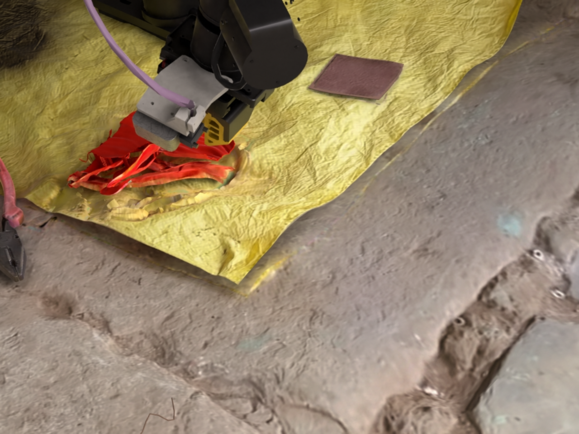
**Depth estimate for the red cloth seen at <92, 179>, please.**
1.89 meters

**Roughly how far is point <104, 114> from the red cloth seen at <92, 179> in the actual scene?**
0.11 meters

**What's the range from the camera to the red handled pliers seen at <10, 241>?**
1.86 meters

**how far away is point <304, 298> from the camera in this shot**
1.74 meters

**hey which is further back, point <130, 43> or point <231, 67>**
point <130, 43>

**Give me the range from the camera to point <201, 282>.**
1.79 meters

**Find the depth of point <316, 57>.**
2.00 meters

